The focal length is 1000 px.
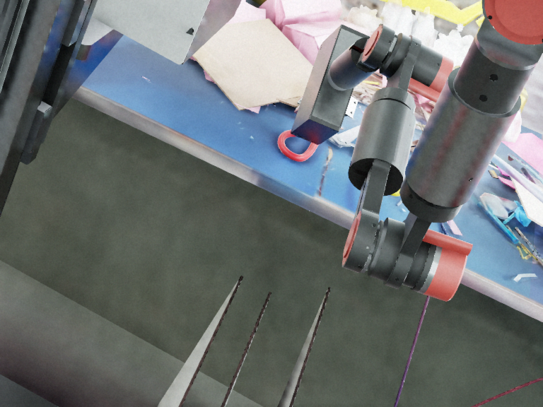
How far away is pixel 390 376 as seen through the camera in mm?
2473

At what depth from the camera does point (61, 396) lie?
1.974 meters

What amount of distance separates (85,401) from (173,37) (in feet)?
4.229

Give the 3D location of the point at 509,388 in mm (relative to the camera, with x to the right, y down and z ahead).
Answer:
(631, 492, 2648)

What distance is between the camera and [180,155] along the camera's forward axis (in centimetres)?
287.4

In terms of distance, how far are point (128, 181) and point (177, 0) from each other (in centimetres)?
185.1

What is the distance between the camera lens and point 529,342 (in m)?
2.874

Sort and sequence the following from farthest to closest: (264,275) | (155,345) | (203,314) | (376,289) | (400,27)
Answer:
(376,289) → (264,275) → (203,314) → (155,345) → (400,27)

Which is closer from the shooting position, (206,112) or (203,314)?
(206,112)

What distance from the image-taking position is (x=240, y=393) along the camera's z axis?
2198 mm

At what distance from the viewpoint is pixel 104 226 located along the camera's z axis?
2.465 m

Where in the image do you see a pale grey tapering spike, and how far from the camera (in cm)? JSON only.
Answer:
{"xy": [195, 363], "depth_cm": 171.3}

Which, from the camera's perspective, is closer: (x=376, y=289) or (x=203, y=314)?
(x=203, y=314)

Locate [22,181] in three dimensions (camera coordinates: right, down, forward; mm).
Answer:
(-616, -55, 2468)

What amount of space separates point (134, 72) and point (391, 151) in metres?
0.459

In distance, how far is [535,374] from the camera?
2757 millimetres

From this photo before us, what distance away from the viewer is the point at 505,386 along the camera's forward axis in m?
2.652

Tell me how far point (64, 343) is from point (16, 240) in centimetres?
32.2
